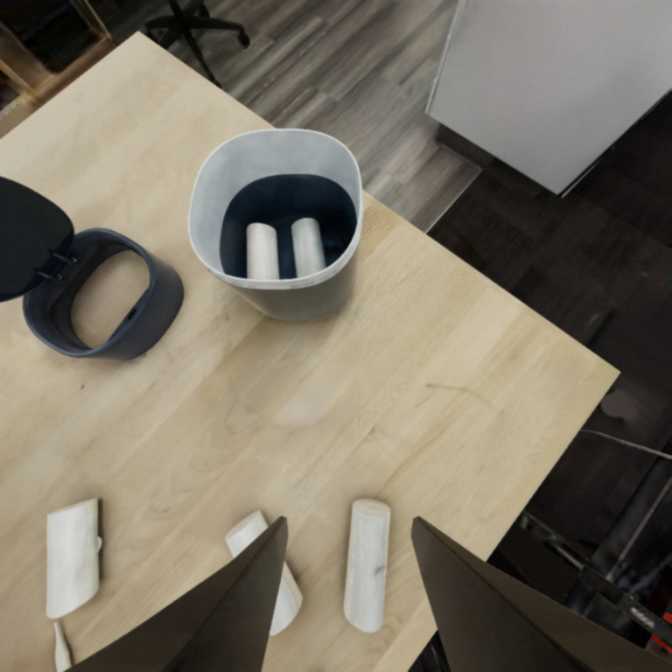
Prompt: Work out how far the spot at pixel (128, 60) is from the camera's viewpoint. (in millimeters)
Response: 360 mm

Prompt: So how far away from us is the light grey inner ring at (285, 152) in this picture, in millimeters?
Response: 204 mm

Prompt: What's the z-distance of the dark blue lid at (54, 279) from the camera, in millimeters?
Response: 247 mm

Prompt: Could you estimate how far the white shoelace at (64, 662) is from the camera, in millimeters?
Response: 209 mm

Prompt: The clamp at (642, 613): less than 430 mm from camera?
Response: yes

